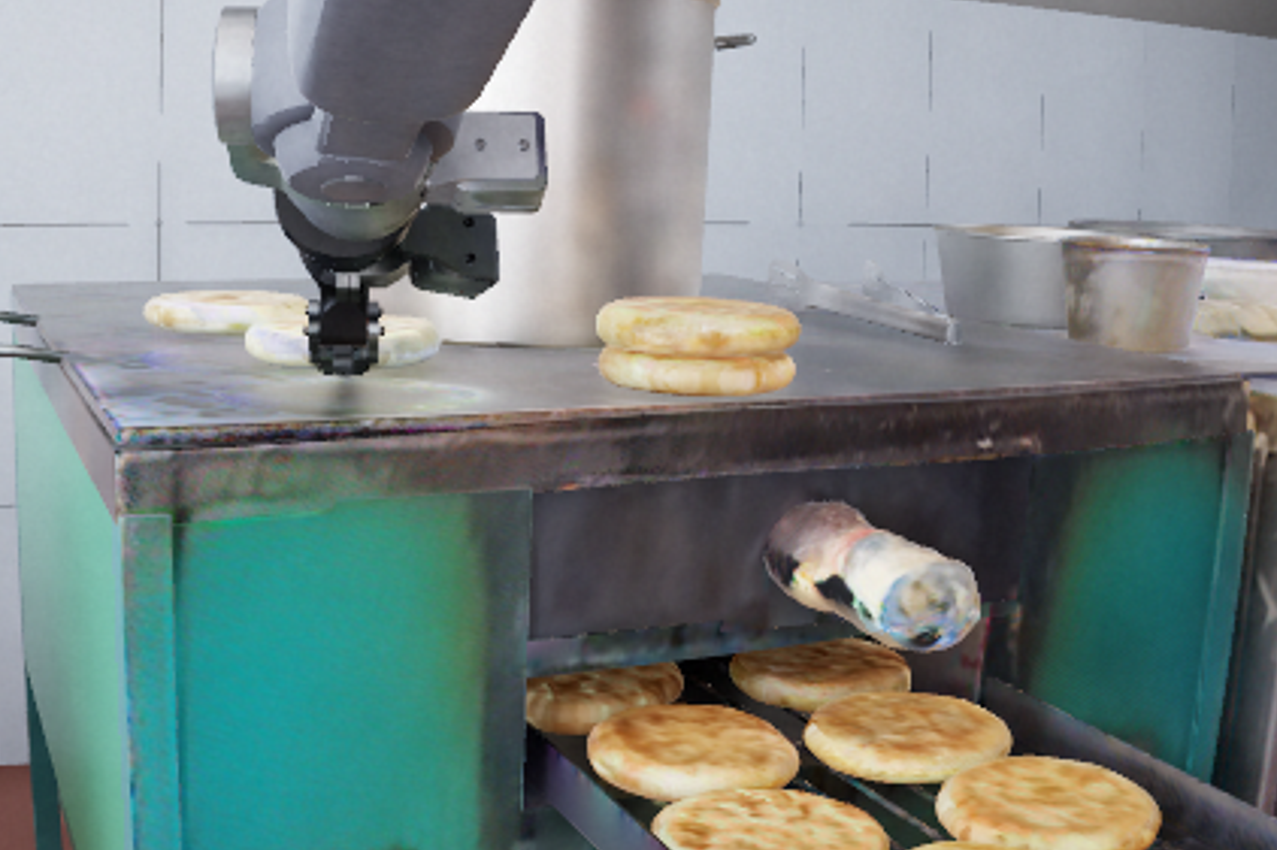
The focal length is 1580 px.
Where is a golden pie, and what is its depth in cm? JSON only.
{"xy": [676, 328], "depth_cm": 86.1}
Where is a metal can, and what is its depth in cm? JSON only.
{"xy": [1099, 294], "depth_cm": 127.3}
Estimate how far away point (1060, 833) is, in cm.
73.1
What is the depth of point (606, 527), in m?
0.841
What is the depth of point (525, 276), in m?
1.052
